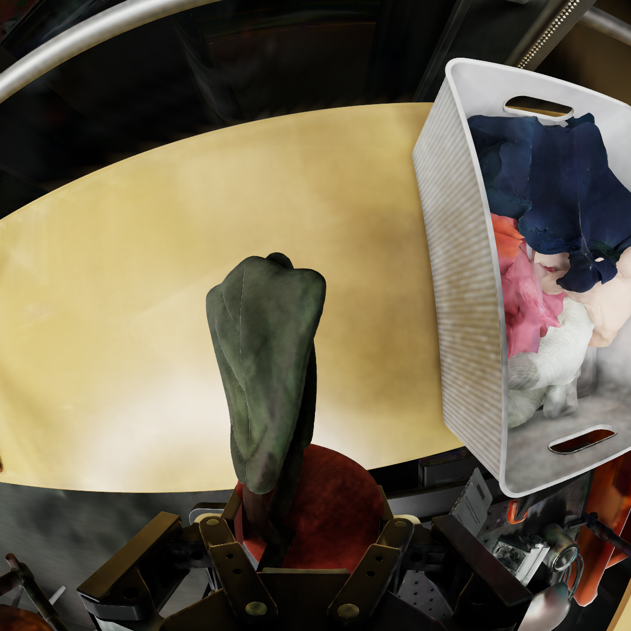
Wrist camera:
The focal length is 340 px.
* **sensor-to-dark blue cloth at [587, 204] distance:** 29 cm.
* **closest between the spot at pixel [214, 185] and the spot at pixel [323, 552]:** The spot at pixel [323, 552].
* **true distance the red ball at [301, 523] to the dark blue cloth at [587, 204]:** 42 cm.
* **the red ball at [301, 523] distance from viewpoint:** 12 cm.
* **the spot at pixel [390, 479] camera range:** 56 cm.
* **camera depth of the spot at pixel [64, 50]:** 21 cm.
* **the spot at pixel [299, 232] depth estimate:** 38 cm.
